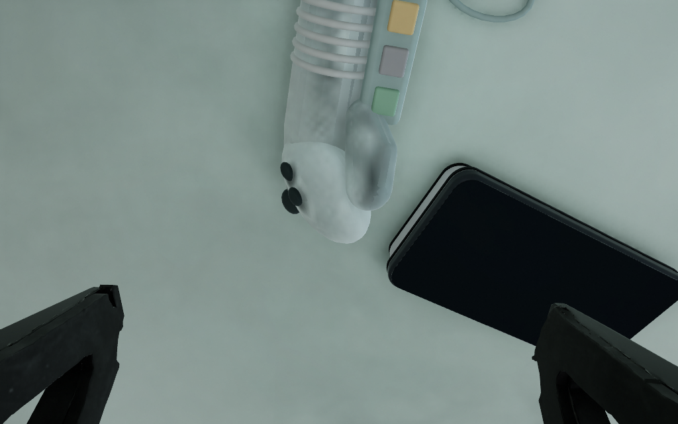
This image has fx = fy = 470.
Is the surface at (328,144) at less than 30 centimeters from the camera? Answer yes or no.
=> Yes.
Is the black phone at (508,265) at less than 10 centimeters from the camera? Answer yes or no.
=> No.
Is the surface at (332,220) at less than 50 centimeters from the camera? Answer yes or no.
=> Yes.
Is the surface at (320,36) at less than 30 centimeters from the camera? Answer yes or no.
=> Yes.
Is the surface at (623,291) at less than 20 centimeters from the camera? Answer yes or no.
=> No.
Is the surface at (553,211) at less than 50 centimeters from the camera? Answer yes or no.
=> Yes.
